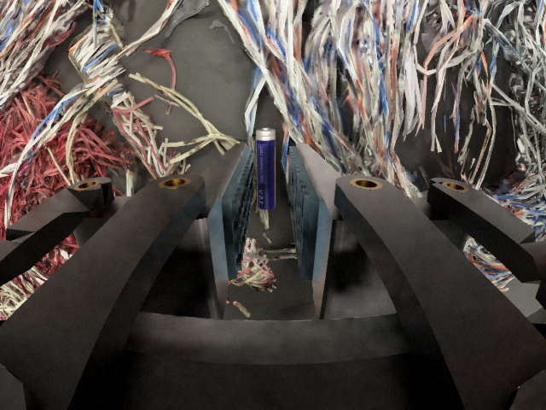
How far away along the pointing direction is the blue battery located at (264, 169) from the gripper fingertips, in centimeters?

2.8 centimeters or so.

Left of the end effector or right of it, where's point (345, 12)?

right

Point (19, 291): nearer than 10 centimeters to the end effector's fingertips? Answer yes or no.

No

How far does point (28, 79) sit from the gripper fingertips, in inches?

7.2 inches in a straight line.

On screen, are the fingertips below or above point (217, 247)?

The fingertips appear above point (217, 247) in the picture.

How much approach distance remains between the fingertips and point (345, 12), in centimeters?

That'd be 1.3 centimeters.

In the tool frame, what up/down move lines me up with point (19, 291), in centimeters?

It's 10.4 centimeters down in the gripper's frame.

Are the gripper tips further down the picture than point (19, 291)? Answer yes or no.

No.

